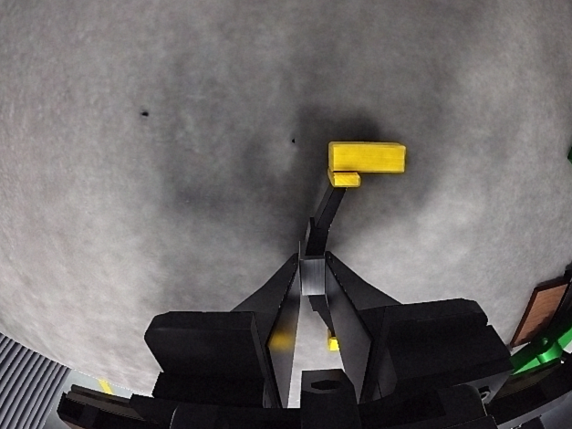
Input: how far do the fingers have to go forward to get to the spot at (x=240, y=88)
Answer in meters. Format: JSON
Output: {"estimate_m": 0.007}
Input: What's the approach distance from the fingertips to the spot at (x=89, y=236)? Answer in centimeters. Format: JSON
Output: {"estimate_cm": 0.6}
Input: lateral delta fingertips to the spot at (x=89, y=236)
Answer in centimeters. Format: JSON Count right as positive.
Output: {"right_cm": -13.3}
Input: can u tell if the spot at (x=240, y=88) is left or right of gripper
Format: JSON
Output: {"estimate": "left"}
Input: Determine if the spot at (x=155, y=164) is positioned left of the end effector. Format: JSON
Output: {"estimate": true}
